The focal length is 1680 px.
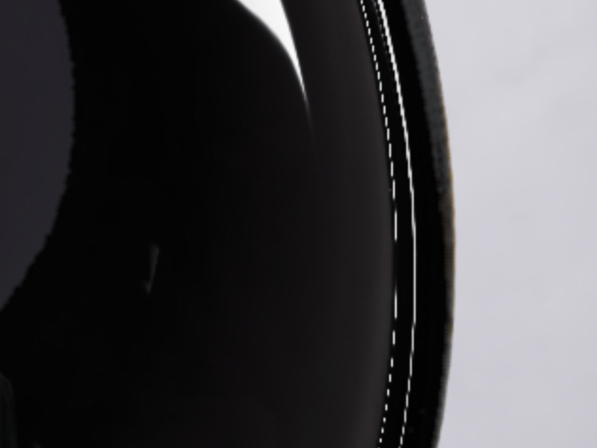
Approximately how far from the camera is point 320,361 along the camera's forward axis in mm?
110

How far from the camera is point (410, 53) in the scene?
0.083 metres

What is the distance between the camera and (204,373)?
126mm

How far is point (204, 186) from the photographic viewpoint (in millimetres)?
128

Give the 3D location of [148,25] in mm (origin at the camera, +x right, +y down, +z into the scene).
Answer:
(-12, -15, 130)

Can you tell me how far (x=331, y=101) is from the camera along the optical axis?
0.351ft

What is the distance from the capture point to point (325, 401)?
4.22 inches

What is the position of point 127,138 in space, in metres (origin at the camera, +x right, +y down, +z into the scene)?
(-0.014, -0.007, 0.136)

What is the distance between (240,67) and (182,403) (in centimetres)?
2.6

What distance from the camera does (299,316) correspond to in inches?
4.52

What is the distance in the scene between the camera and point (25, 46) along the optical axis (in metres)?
0.139

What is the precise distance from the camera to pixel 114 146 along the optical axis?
0.137 m

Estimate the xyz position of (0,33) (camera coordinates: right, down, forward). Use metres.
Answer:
(-0.025, -0.016, 0.139)

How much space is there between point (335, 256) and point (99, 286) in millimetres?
35
